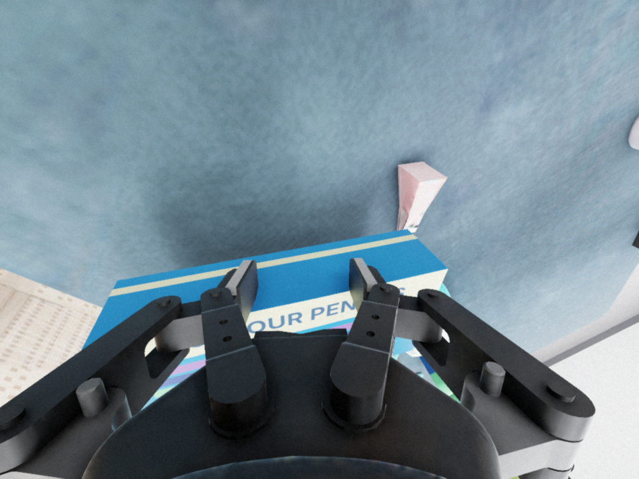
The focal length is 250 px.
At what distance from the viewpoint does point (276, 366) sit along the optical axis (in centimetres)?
7.0

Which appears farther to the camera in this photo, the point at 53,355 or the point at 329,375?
the point at 53,355

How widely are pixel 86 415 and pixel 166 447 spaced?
30 mm

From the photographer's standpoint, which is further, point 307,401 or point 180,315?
point 180,315

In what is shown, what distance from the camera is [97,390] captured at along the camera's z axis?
0.205 ft

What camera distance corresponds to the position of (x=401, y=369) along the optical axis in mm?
69

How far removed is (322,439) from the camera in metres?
0.051

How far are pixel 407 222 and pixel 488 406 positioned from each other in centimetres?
20.8

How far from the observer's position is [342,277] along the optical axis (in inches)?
6.43

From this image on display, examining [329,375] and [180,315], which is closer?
[329,375]

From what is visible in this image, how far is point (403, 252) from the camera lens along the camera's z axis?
18.4 centimetres

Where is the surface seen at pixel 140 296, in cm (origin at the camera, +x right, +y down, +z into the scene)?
(-10.6, 3.4, 14.9)

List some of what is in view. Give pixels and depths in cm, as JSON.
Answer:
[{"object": "pink block", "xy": [415, 191], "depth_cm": 21.7}]

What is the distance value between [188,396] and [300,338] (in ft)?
0.108

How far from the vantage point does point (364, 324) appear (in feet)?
0.255

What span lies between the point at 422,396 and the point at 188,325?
0.283 feet

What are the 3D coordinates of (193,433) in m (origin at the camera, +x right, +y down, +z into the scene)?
(-0.026, 0.040, 0.052)

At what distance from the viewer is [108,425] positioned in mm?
61
